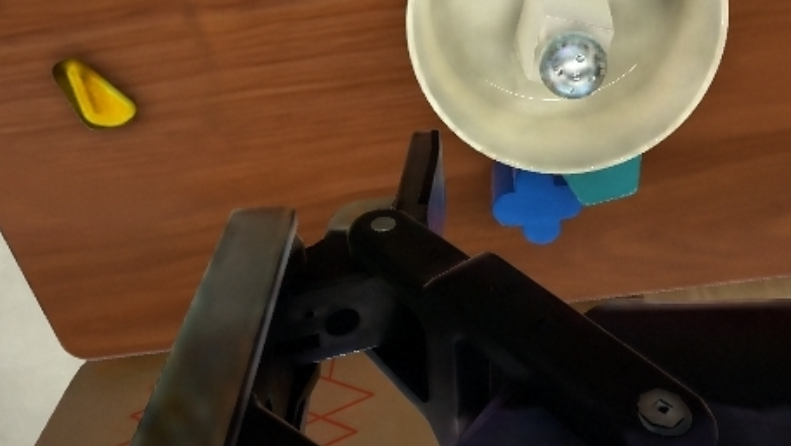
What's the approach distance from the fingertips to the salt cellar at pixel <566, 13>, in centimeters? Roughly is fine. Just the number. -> 11
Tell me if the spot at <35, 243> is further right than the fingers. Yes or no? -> no
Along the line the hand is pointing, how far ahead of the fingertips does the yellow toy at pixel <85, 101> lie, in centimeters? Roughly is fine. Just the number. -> 15
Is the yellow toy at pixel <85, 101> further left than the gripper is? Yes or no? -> yes
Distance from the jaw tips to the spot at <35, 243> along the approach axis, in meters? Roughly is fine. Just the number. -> 0.16
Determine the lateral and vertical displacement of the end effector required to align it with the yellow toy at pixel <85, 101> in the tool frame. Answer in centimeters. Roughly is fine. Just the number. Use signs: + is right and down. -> (-23, 5)
